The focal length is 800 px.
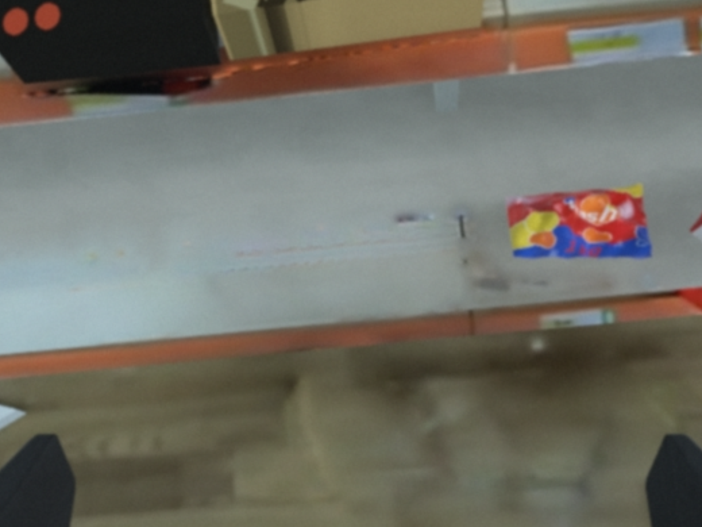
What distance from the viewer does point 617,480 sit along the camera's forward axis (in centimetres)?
104.4

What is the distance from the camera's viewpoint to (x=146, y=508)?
107.7 centimetres

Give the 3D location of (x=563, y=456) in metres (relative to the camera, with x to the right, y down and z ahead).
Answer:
(0.283, 0.257, 1.059)

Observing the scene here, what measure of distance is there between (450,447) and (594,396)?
0.209 meters

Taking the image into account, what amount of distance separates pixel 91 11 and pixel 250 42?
0.330 ft

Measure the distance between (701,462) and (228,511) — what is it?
1025 millimetres

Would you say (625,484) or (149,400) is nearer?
(625,484)

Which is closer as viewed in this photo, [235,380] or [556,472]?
[556,472]

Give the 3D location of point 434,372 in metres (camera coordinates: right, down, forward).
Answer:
(0.116, 0.151, 1.110)

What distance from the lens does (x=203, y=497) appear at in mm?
1076

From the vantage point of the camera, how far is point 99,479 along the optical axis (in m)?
1.095

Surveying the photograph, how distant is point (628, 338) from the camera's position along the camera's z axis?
1.106 m

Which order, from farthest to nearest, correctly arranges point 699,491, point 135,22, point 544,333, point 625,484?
point 544,333
point 625,484
point 135,22
point 699,491

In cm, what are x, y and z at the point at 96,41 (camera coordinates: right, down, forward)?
(-16.2, -14.1, 51.6)

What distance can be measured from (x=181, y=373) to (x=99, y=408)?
0.125 meters

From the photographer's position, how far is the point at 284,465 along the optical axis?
1083 mm

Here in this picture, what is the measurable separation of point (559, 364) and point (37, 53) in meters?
0.806

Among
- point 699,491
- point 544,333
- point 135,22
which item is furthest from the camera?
point 544,333

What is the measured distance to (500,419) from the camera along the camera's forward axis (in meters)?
1.082

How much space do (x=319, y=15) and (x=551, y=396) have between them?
72.7 cm

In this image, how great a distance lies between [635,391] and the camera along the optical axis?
1.081 metres

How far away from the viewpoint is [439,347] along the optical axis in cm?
112.2
